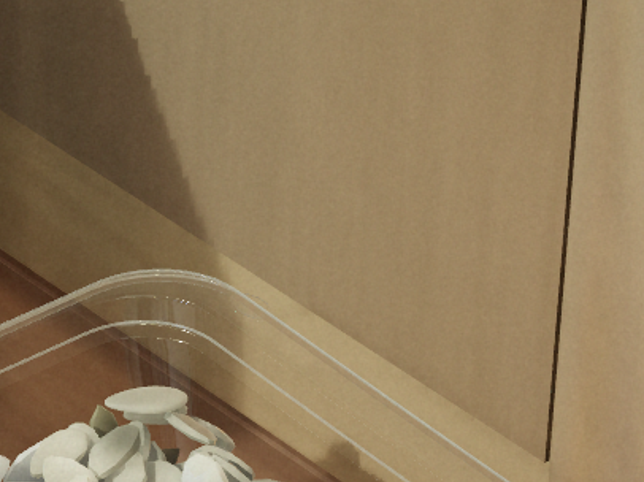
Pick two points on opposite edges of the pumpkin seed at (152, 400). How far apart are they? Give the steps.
Actual span ≈ 1.8 cm
Endpoints: (105, 400), (187, 400)
Span in the image = 187 - 105 = 82 px
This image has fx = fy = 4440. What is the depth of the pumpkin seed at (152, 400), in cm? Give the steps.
Distance from the camera = focal length · actual span / span in the image = 4440 · 1.8 / 82 = 97.5 cm
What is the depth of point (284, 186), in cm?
99.7
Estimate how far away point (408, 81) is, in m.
0.95
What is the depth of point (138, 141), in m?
1.04
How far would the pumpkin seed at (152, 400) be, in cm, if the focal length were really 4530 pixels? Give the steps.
Distance from the camera = focal length · actual span / span in the image = 4530 · 1.8 / 82 = 99.4 cm
